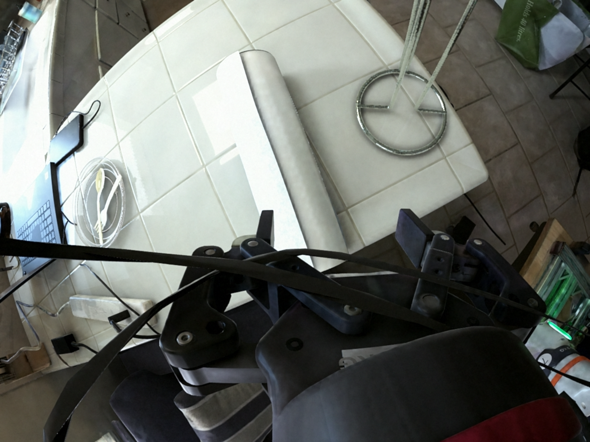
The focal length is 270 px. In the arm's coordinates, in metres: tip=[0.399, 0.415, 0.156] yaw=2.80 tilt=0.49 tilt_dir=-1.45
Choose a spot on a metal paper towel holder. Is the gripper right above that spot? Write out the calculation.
Metal paper towel holder: at (409, 55)
Where the gripper would land: (342, 216)
Offset right in the picture ≈ 0.070 m
Offset up in the picture ≈ 0.143 m
Picture right, in the arm's axes = (cos(yaw), sin(yaw)) = (cos(2.80), sin(2.80)) = (-0.942, 0.335)
Picture up, in the arm's axes = (-sin(yaw), cos(yaw)) = (-0.335, -0.942)
Move = offset right × picture right + offset up × picture up = 0.070 × (-0.942, 0.335) + 0.143 × (-0.335, -0.942) = (-0.114, -0.111) m
New position = tip + move = (0.399, 0.415) + (-0.114, -0.111) = (0.285, 0.304) m
Length of the move = √((-0.114)² + (-0.111)²) = 0.159 m
Lined up (within 0.02 m)? 0.159 ≥ 0.02, so no
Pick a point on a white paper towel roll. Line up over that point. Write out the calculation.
White paper towel roll: at (297, 203)
Where the gripper would land: (342, 216)
Offset right in the picture ≈ -0.043 m
Offset up in the picture ≈ 0.014 m
Picture right, in the arm's axes = (cos(yaw), sin(yaw)) = (cos(2.80), sin(2.80)) = (-0.942, 0.335)
Picture up, in the arm's axes = (-sin(yaw), cos(yaw)) = (-0.335, -0.942)
Move = offset right × picture right + offset up × picture up = -0.043 × (-0.942, 0.335) + 0.014 × (-0.335, -0.942) = (0.036, -0.028) m
New position = tip + move = (0.399, 0.415) + (0.036, -0.028) = (0.435, 0.387) m
Length of the move = √(0.036² + (-0.028)²) = 0.046 m
Lined up to begin with (within 0.02 m)? 0.046 ≥ 0.02, so no
